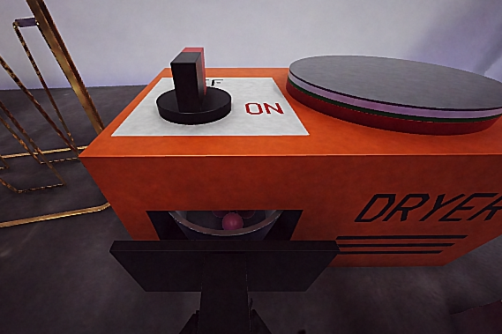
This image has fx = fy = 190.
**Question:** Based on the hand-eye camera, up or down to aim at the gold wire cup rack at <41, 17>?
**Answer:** up

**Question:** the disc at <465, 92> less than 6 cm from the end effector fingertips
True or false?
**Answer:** false

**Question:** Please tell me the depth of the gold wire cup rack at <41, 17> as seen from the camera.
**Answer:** about 12.7 cm

